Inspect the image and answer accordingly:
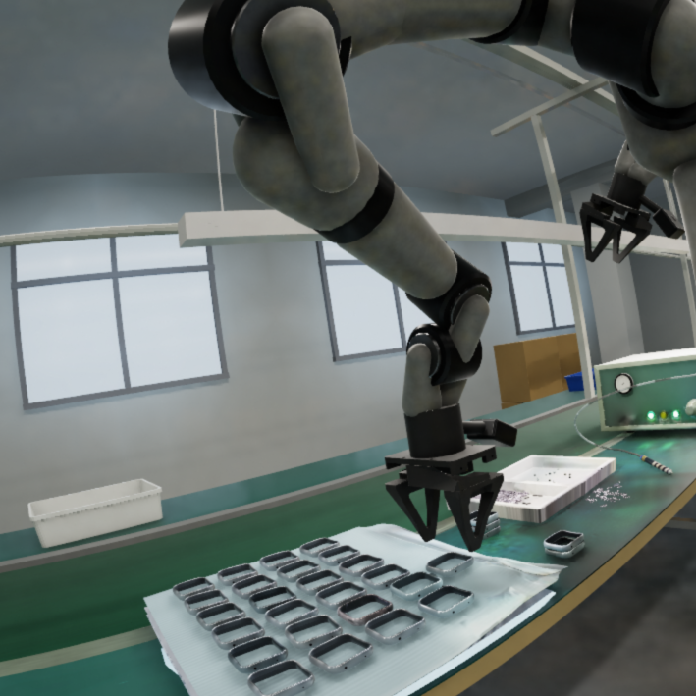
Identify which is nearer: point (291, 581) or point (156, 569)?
point (291, 581)

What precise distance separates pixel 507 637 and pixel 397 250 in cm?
34.7

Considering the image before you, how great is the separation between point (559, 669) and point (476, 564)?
1026 mm

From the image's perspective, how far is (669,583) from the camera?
1.382 metres

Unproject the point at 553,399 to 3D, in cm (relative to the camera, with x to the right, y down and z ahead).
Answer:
(84.1, 20.5, 194.5)

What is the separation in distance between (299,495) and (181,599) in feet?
1.981

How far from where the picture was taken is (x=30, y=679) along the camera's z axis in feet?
1.204

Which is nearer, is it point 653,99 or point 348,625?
point 653,99

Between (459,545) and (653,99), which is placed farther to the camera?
(459,545)

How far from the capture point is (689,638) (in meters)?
1.043

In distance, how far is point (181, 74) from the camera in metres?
0.241

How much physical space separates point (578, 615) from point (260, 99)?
171.6 centimetres

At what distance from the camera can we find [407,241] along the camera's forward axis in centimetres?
35.2

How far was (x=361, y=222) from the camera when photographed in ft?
1.043

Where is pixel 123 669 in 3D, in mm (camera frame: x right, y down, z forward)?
(-232, 318, 401)

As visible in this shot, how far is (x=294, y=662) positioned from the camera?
0.334 meters

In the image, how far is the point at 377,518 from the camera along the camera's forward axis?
33.74 inches
